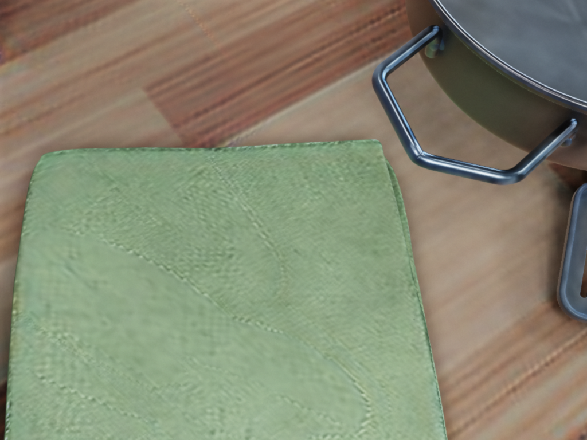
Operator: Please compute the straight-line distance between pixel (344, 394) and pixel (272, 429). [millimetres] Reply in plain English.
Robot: roughly 20 mm
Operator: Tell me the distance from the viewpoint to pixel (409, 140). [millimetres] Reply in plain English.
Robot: It's about 168 mm away.
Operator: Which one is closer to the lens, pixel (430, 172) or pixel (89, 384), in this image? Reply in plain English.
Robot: Pixel (89, 384), by the look of it.
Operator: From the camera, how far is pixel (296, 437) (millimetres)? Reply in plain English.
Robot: It's 212 mm away.
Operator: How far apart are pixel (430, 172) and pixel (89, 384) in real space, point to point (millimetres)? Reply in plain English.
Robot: My estimate is 114 mm.
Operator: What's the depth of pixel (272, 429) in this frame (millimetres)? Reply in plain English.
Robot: Close to 212 mm.
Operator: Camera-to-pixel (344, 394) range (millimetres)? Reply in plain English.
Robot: Around 217 mm.
